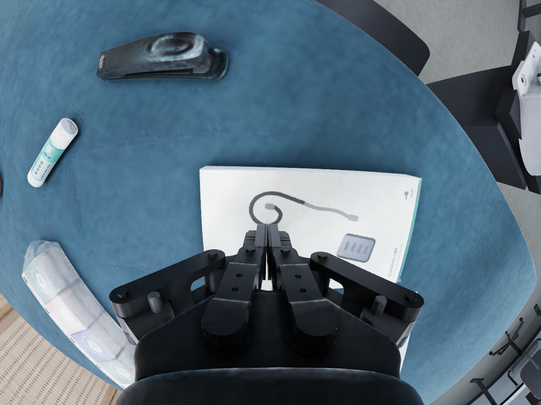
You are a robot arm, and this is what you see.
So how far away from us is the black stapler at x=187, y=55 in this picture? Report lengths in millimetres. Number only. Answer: 126
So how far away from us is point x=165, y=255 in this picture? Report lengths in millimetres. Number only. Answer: 215
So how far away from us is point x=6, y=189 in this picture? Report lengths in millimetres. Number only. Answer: 188
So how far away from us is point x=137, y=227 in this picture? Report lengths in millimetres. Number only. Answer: 207
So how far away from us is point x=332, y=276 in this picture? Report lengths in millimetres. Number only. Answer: 99
